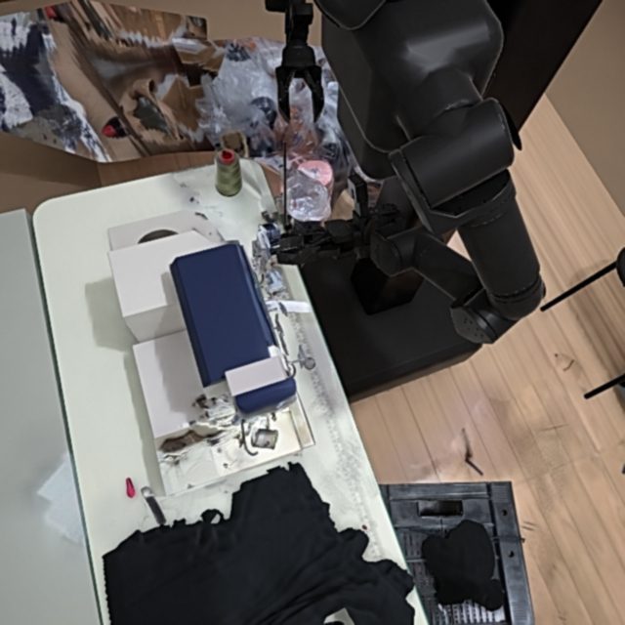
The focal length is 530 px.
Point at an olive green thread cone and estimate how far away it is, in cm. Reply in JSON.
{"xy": [228, 185], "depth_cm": 124.3}
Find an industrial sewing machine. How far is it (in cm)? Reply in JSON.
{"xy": [208, 312], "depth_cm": 83.6}
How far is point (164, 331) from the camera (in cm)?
102.4
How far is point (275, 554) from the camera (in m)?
0.967
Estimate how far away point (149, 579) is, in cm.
93.8
